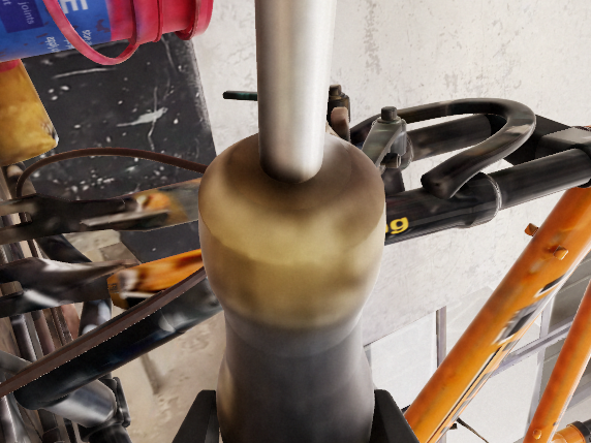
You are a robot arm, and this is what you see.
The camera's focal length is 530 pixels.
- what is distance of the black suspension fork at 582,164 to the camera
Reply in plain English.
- Maybe 37.7cm.
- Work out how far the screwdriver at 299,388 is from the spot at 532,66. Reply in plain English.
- Straight line: 96.5cm.
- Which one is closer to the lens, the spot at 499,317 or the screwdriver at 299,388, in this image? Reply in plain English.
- It's the screwdriver at 299,388.
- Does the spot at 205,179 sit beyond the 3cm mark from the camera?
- yes
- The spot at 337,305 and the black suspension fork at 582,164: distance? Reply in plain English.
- 37.3cm
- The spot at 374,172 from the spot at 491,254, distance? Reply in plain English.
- ~108.0cm
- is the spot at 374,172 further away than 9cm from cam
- no
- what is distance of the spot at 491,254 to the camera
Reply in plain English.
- 107.1cm from the camera.
